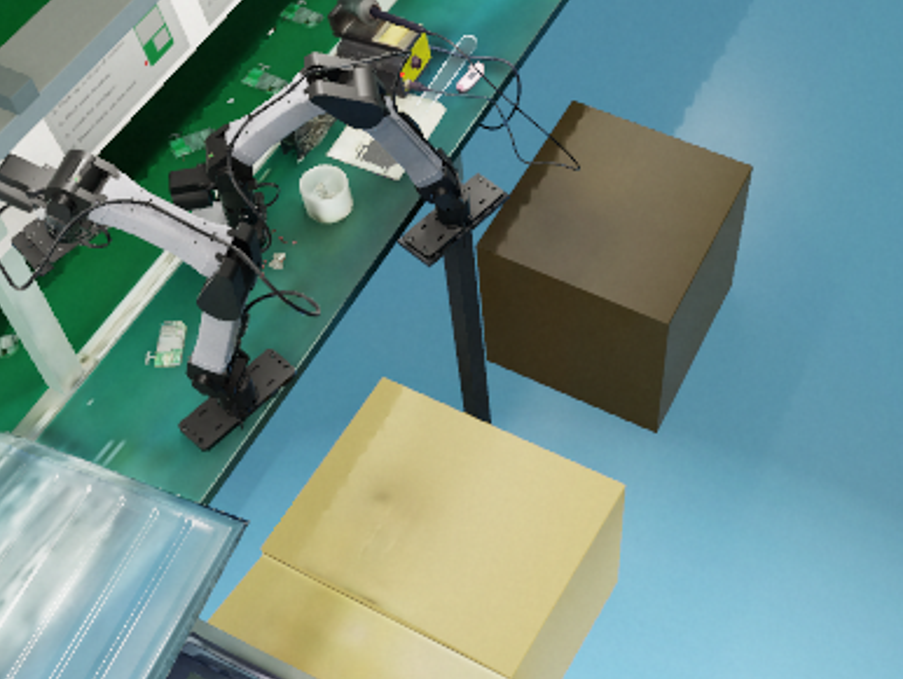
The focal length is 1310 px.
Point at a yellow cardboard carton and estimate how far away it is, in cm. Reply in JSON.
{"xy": [443, 478], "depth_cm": 245.0}
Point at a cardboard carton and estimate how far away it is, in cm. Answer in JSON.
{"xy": [660, 256], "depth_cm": 276.0}
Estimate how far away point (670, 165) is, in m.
2.91
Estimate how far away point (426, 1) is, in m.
2.74
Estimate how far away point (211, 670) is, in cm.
201.5
